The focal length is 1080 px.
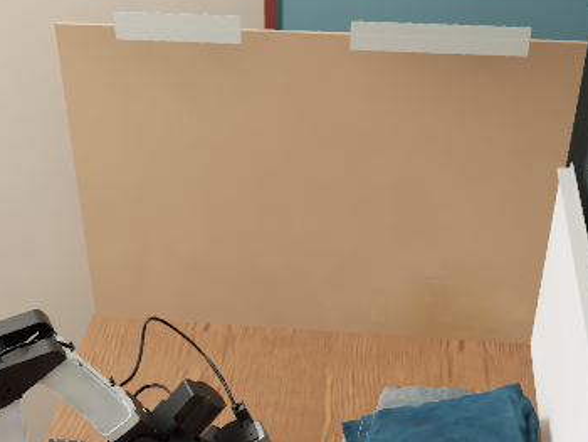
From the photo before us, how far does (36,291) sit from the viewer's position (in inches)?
80.81

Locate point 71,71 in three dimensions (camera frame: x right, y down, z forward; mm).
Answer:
(-362, -243, 1762)

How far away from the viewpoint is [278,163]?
1824 mm

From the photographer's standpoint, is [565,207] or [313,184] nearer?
[565,207]

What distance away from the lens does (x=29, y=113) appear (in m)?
1.828

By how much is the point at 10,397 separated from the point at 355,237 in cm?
75.1

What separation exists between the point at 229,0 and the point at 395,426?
2.342 ft

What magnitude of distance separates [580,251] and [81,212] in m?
0.865

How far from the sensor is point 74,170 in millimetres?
1886

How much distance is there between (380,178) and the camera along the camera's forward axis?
5.976 feet

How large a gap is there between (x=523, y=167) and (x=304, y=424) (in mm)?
561

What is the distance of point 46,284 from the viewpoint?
6.695 feet

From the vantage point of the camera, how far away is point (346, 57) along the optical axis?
1.702 meters

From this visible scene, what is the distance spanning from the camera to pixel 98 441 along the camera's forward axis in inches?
70.40

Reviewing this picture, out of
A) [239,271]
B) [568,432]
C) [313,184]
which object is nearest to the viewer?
[568,432]

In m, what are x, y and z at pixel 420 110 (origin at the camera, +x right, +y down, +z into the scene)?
(0.202, -0.176, 1.741)

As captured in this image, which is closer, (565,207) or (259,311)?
(565,207)

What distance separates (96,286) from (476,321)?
70.6 centimetres

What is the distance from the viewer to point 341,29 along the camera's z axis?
1.689 metres

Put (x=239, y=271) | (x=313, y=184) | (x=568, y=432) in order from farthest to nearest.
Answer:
(x=239, y=271) → (x=313, y=184) → (x=568, y=432)

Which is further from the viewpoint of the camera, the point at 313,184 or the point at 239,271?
the point at 239,271

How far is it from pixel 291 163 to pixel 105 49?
358 millimetres

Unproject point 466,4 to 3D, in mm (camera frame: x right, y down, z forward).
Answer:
(258, -324, 1647)
